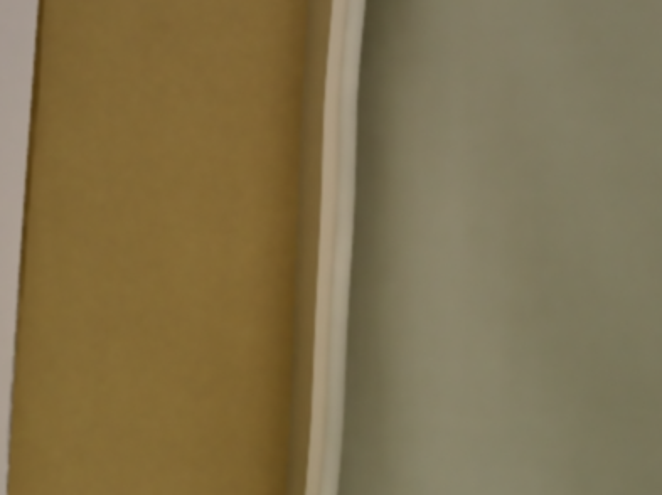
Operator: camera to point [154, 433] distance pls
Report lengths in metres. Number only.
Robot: 0.188
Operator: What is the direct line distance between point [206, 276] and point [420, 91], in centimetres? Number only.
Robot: 5.5
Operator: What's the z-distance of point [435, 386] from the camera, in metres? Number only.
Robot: 0.197
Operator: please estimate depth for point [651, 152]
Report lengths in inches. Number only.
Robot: 7.8
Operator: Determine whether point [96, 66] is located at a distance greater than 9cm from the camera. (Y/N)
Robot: Y
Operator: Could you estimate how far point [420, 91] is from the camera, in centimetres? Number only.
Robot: 20.0
